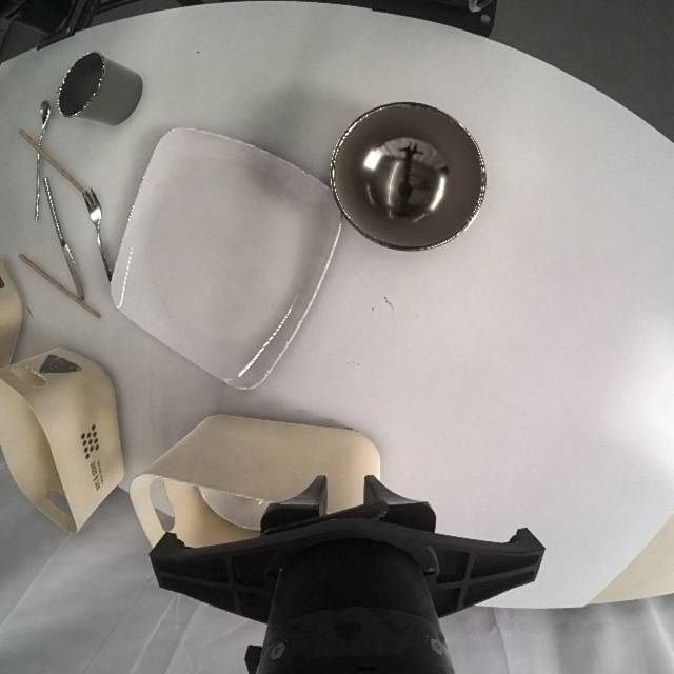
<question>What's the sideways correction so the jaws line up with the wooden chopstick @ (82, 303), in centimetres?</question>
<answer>Left 35.9 cm.</answer>
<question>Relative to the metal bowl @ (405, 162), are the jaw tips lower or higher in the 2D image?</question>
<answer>Lower.</answer>
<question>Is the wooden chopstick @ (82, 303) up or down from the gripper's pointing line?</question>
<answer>Up.</answer>
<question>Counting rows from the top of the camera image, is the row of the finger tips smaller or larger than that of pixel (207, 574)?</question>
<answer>Smaller.</answer>
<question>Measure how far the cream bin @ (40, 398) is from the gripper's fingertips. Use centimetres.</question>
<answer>36.5 cm.</answer>
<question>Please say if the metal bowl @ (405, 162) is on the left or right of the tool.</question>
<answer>Right.</answer>
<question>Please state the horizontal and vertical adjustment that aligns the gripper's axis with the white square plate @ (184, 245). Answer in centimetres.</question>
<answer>Left 16.9 cm / up 18.8 cm.</answer>
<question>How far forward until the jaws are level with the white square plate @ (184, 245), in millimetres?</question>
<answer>147 mm.</answer>
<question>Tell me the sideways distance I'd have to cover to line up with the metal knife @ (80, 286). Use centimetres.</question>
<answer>Left 36.0 cm.</answer>
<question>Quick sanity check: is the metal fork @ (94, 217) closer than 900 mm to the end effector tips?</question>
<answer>Yes.</answer>
